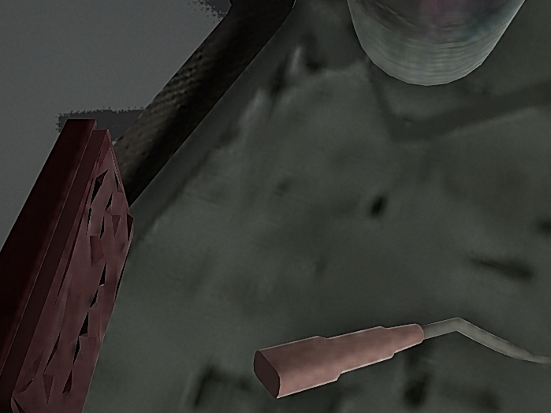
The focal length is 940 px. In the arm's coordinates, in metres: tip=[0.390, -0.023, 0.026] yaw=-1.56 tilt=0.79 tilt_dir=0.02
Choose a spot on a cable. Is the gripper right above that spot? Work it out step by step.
Cable: pixel (310, 363)
Where the gripper would land: (400, 186)
Error right in the picture ≈ -0.019 m
Error up in the picture ≈ -0.039 m
Picture right, in the arm's axes = (cos(yaw), sin(yaw)) = (cos(-1.56), sin(-1.56)) = (0.011, -1.000)
Picture up, in the arm's axes = (-sin(yaw), cos(yaw)) = (1.000, 0.011)
Move = error right × picture right + error up × picture up = -0.019 × (0.011, -1.000) + (-0.039) × (1.000, 0.011) = (-0.039, 0.019) m
Target = tip + move = (0.390, -0.023) + (-0.039, 0.019) = (0.351, -0.004) m
Length of the move = √((-0.039)² + 0.019²) = 0.043 m
Lined up (within 0.02 m)? 0.043 ≥ 0.02, so no
